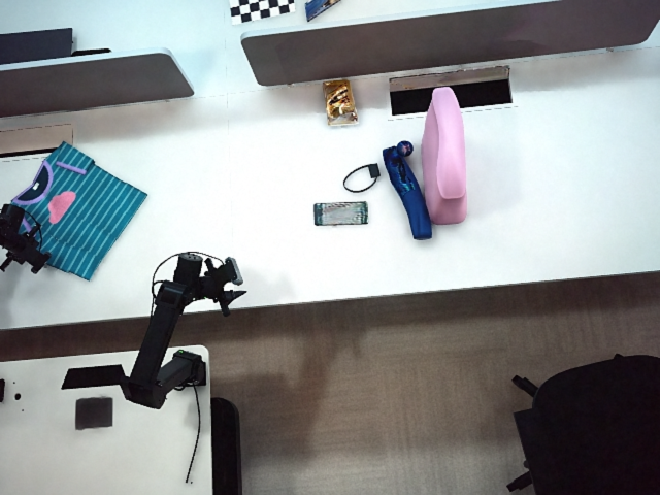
Operator: The pink upright slab at (x=442, y=120) nearer to the lens than the cable hatch lid at (x=44, y=139)? Yes or no?
Robot: Yes
Operator: The point at (x=476, y=471) nearer to the lens than the point at (x=623, y=240)? Yes or no?
Robot: No
Operator: How far is the pink upright slab at (x=442, y=120) from the phone at (x=361, y=211) (m)?
Robot: 0.39 metres
Operator: Compute the depth of the blue bent cylinder at (x=414, y=203) in camera coordinates. Use m.
Robot: 2.31 metres
Operator: Range to the phone at (x=361, y=211) (m)?
Robot: 2.37 metres
